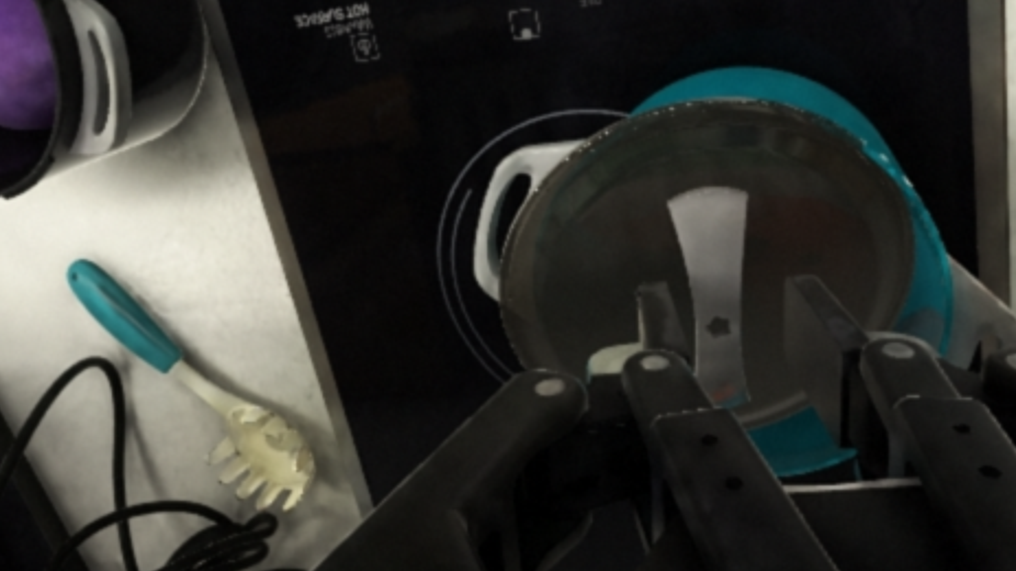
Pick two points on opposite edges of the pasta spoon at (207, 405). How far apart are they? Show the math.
Physical span: about 16.6 cm
Edges: (68, 266), (300, 498)
Apparent span = sqrt((300 - 68)^2 + (498 - 266)^2) = 328 px
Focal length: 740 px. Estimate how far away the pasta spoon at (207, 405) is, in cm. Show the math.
Distance = focal length * physical span / apparent span = 740 * 16.6 / 328 = 37.5 cm
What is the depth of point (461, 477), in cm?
9.9
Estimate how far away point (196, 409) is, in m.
0.392
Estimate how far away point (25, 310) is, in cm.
40.2
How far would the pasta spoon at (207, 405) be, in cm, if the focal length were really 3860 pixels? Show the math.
Distance = focal length * physical span / apparent span = 3860 * 16.6 / 328 = 195.4 cm
